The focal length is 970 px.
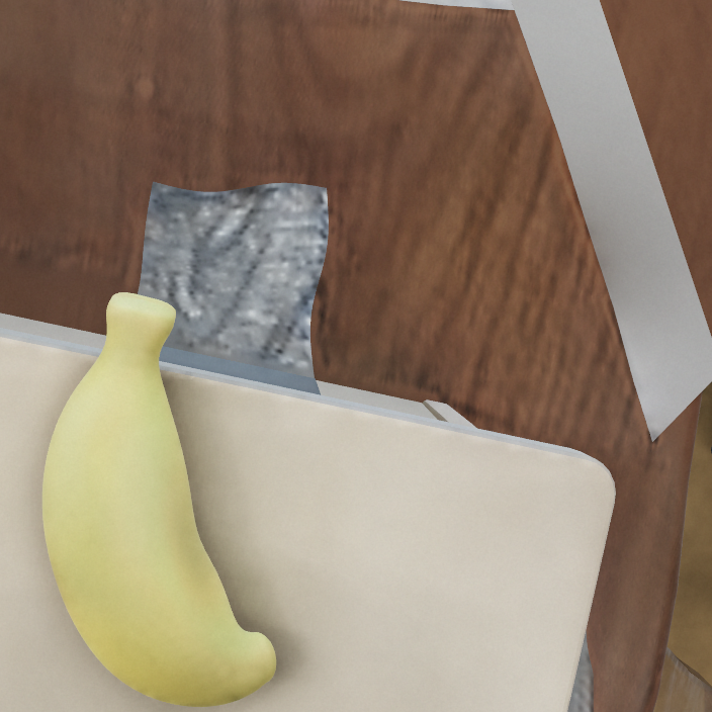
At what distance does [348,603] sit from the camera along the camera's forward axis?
0.550 ft

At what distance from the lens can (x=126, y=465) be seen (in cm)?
14.0

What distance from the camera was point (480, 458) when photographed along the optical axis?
0.17 m

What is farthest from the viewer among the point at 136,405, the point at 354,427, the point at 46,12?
the point at 46,12

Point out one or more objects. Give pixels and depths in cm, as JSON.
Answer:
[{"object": "yellow banana", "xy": [134, 559], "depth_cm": 14.1}]

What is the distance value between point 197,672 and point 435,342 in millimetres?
138

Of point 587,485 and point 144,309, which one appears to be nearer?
point 144,309

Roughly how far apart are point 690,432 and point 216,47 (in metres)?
0.17

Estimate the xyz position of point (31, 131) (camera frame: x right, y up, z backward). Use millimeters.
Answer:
(-87, 60, -250)

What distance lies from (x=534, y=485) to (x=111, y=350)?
7.4 centimetres

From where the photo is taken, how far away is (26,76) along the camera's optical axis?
0.25 m

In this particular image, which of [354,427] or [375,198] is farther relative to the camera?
[375,198]

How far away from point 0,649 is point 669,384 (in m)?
0.19

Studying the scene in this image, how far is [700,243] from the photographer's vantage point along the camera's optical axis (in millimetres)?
271

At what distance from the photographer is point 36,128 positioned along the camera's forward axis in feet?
0.82

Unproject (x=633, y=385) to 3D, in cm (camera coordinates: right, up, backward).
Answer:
(7.5, -0.8, -27.4)

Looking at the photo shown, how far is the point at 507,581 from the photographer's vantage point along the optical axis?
0.17 metres

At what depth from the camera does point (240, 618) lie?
0.17m
